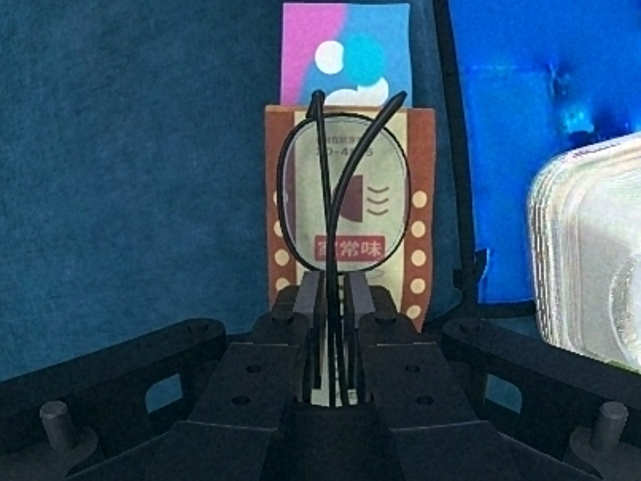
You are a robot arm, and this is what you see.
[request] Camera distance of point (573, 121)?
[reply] 207 millimeters.
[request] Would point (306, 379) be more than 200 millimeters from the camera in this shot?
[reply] Nope.
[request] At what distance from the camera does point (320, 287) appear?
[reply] 121 millimeters.
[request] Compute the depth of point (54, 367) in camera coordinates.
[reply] 69 millimeters.
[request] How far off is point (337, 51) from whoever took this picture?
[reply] 161 millimeters.
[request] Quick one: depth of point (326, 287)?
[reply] 132 millimeters.
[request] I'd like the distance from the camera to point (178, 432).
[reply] 46 millimeters.
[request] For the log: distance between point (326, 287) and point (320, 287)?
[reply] 11 millimeters.
